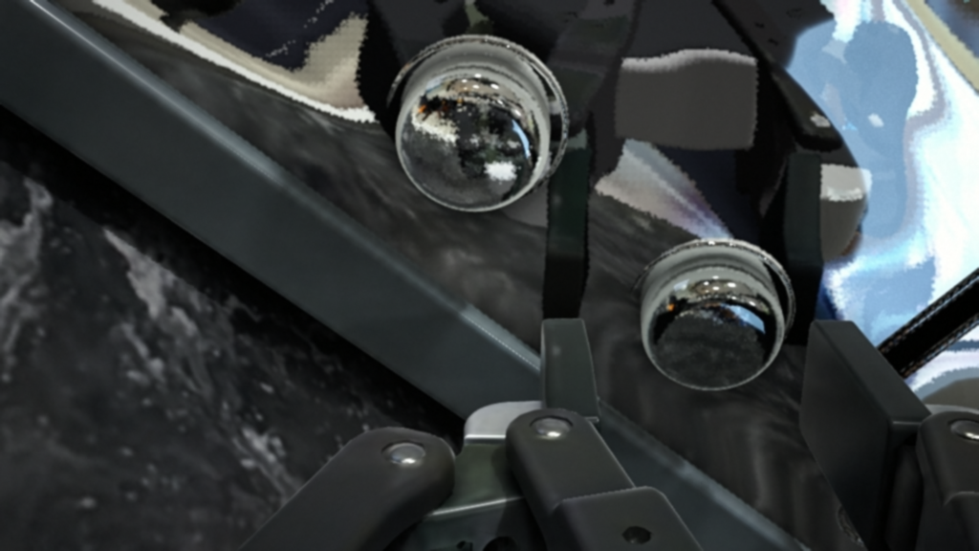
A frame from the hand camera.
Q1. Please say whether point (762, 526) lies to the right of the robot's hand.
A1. yes

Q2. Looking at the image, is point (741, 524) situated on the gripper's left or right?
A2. right

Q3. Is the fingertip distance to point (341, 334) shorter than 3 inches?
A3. yes

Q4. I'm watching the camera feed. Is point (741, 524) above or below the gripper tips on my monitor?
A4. below

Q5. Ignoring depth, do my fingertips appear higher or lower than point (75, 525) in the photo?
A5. higher

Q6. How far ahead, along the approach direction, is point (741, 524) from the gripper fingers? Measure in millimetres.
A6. 17 millimetres

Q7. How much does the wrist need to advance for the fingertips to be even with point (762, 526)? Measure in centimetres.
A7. 1.8 centimetres

